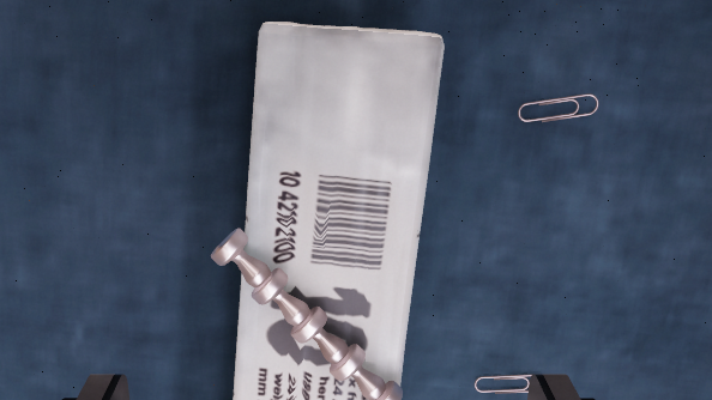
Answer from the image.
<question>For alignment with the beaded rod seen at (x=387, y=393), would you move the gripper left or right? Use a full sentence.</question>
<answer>To reach the beaded rod seen at (x=387, y=393), the hand has to go right.</answer>
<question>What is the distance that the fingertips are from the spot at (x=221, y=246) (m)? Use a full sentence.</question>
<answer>The spot at (x=221, y=246) lies roughly 0.061 m from the fingertips.</answer>
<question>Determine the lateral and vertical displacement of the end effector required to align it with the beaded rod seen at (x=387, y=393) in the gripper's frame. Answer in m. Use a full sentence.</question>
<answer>The sideways and vertical offset from the gripper's axis to the beaded rod seen at (x=387, y=393) is 0.017 m right and 0.026 m down.</answer>
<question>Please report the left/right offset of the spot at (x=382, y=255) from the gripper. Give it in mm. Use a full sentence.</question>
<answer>The left/right gap between the gripper fingers and the spot at (x=382, y=255) measures 15 mm right.</answer>
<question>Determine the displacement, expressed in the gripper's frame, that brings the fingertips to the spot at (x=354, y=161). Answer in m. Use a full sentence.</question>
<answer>The hand-frame displacement from the fingertips to the spot at (x=354, y=161) is 0.007 m right, 0.038 m up and 0.060 m forward.</answer>
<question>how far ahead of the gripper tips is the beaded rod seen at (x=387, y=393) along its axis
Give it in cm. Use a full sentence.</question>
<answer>Depth-wise, along the approach, the beaded rod seen at (x=387, y=393) lies in front of the fingers by 4.5 cm.</answer>
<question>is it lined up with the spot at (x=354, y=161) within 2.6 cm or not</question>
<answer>nope</answer>
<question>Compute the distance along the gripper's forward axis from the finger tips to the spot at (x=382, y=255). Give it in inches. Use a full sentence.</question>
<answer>The forward offset of the spot at (x=382, y=255) from the gripper's fingertips along the approach axis is 2.2 in.</answer>
